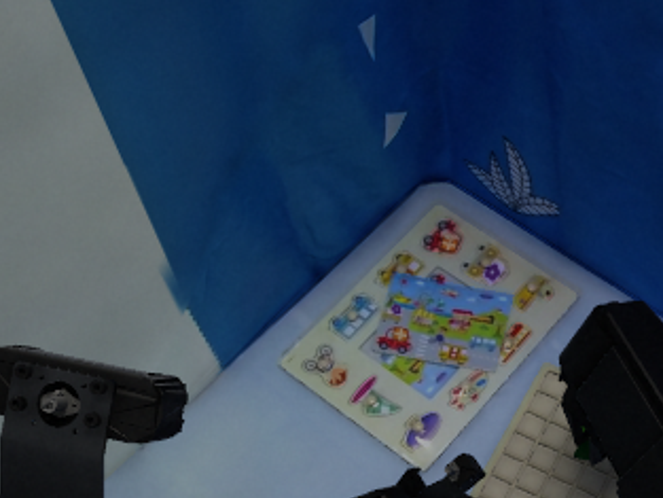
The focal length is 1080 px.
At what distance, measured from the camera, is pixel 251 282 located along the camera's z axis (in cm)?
124.2

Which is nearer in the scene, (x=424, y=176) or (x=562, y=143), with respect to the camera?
(x=562, y=143)

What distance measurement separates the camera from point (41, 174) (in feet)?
2.945

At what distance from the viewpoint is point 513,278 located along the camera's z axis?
4.250ft

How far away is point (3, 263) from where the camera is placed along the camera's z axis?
3.015 feet

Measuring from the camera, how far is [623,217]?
1159 mm

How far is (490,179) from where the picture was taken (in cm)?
133.8

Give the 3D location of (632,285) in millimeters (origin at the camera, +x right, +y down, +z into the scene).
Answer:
(354, 42, 1250)

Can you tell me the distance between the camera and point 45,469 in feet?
1.641

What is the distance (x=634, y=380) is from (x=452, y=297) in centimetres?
44.7

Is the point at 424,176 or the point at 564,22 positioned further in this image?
the point at 424,176

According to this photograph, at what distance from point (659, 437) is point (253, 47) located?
506 millimetres

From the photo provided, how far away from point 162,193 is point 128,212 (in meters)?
0.041

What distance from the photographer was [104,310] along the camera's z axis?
104.5 centimetres

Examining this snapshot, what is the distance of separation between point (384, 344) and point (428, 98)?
287 millimetres

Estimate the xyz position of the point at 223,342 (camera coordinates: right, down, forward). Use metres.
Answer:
(-0.123, 0.107, 1.245)

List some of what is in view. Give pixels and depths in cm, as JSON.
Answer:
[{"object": "cream puzzle board", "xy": [431, 376], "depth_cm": 123.2}]
